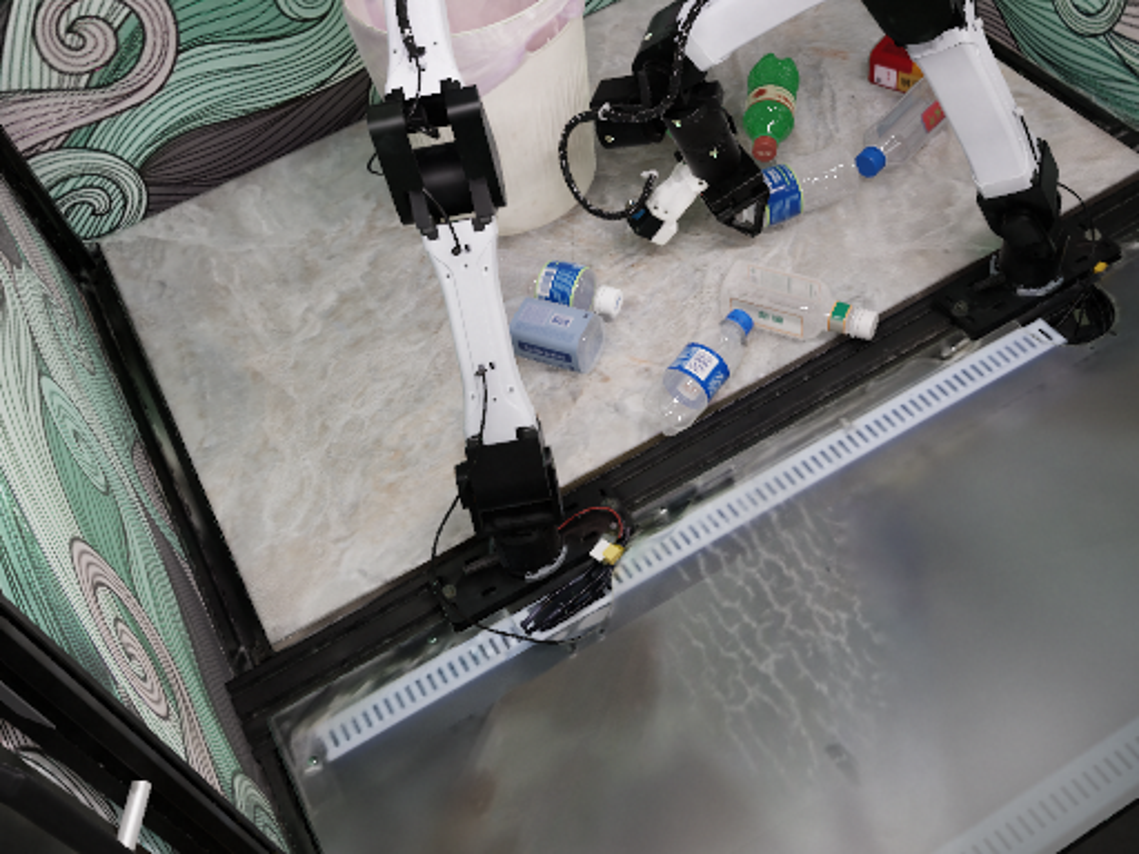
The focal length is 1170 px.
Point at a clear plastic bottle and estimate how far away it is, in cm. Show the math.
Pixel: (793, 192)
Edges: (798, 160), (814, 209)
Apparent size = √((814 - 798)² + (209 - 160)²) = 52 px
Real size ≈ 5.9 cm
Distance from the camera = focal length × real size / apparent size = 1170 × 5.9 / 52 = 132.8 cm
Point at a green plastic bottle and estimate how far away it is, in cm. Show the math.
Pixel: (775, 98)
Edges: (747, 96), (796, 101)
Apparent size = √((796 - 747)² + (101 - 96)²) = 49 px
Real size ≈ 5.8 cm
Distance from the camera = focal length × real size / apparent size = 1170 × 5.8 / 49 = 138.5 cm
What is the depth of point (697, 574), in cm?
110.2
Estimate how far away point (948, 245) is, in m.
1.31
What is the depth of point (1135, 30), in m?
1.38
